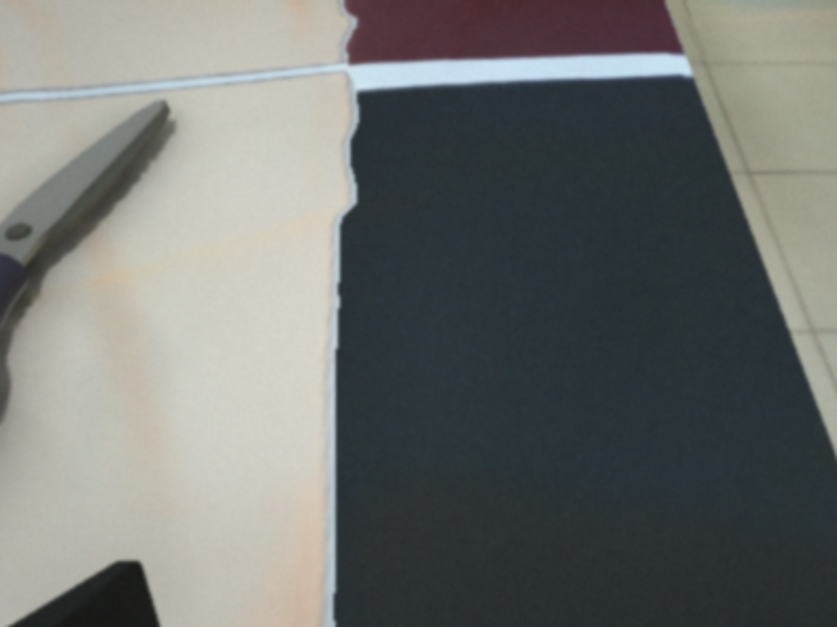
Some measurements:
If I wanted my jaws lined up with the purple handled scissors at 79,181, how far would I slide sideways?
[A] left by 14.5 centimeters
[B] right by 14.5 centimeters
[A]
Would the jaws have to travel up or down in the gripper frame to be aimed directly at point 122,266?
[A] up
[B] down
[B]
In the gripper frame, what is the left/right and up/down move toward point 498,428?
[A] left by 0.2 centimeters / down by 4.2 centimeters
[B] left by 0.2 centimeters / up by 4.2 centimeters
[A]
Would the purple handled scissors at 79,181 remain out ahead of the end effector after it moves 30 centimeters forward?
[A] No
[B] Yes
[A]
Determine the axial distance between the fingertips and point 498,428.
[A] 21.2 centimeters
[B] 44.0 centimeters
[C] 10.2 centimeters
[C]
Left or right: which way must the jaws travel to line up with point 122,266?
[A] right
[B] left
[B]
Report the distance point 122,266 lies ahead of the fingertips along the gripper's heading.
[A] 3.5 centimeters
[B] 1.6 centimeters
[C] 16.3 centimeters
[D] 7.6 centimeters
[C]
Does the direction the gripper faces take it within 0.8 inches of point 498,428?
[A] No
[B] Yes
[A]
